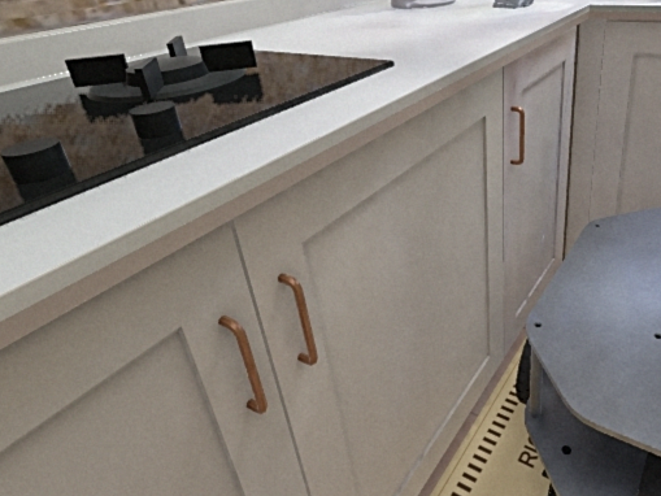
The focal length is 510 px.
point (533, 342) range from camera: 763 mm
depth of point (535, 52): 826 mm
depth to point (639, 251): 887 mm
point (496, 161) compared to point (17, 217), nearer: Point (17, 217)
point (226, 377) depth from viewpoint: 486 mm
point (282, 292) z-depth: 509 mm
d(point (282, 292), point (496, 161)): 479 mm
